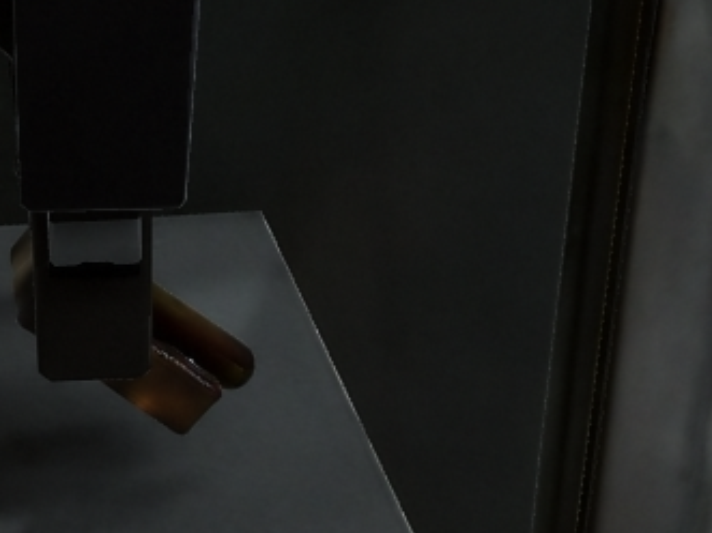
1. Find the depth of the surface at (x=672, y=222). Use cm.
49.4
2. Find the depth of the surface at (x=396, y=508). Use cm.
30.7
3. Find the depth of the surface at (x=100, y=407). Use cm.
34.0
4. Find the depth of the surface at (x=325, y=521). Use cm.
30.2
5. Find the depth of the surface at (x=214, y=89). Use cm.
43.6
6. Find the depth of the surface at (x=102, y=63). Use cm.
21.5
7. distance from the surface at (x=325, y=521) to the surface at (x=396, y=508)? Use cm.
1.6
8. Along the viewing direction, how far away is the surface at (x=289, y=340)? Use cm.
37.5
